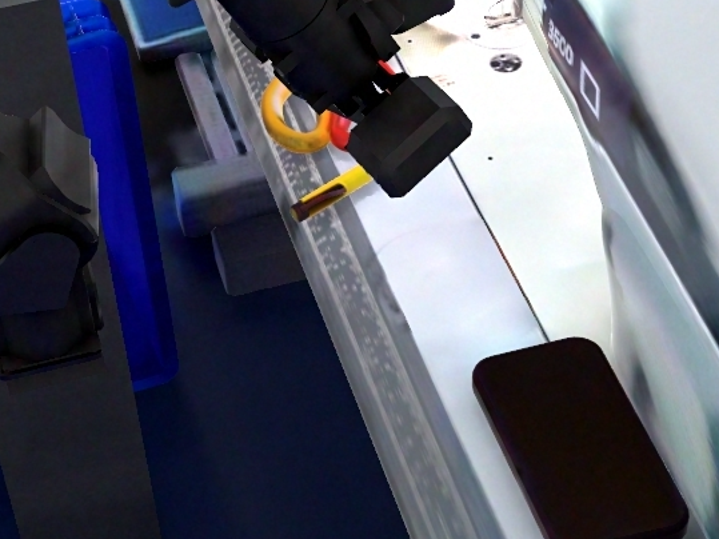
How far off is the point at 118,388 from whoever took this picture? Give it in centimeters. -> 174.0 cm.
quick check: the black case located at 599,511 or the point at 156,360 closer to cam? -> The black case located at 599,511.
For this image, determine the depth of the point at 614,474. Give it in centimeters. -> 102.5 cm.
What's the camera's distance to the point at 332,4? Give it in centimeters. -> 97.1 cm.
